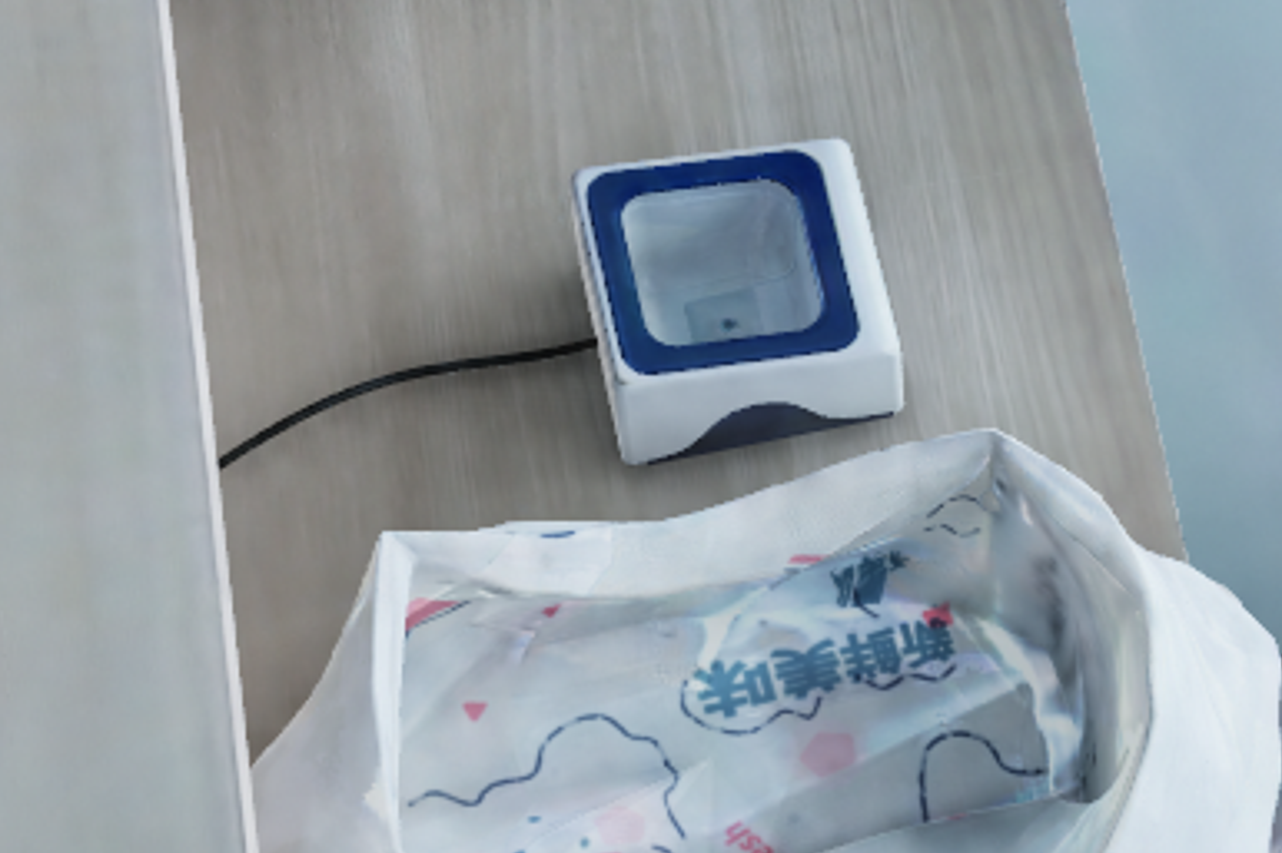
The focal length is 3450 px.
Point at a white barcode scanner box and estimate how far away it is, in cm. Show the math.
Position in the image: (752, 323)
Edge pixels: (709, 152), (766, 440)
Apparent size = sqrt((766 - 709)^2 + (440 - 152)^2) = 294 px
True size ≈ 11.0 cm
Distance = focal length * true size / apparent size = 3450 * 11.0 / 294 = 129.1 cm
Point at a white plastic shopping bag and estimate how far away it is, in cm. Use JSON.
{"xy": [905, 784], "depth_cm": 125.9}
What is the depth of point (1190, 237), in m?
2.160
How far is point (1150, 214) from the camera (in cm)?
216.8
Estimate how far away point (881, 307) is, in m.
1.271
